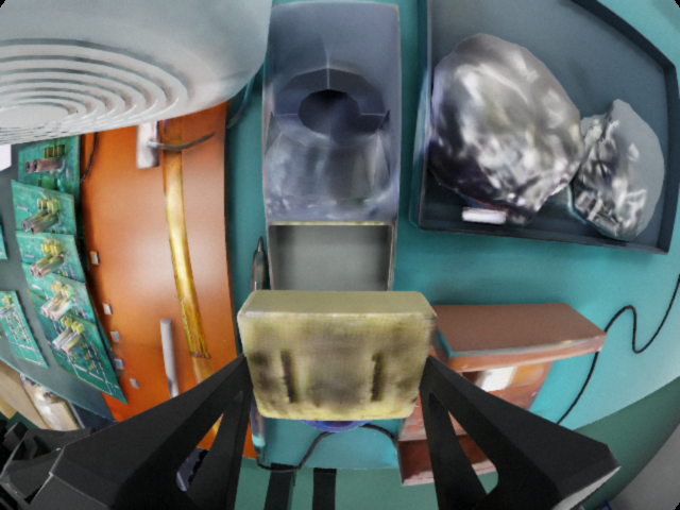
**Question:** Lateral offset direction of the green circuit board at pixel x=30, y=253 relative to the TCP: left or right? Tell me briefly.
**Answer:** My answer: left.

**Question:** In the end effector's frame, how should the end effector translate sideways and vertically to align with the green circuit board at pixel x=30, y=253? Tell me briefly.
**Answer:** Move 0.316 m left and 0.015 m up.

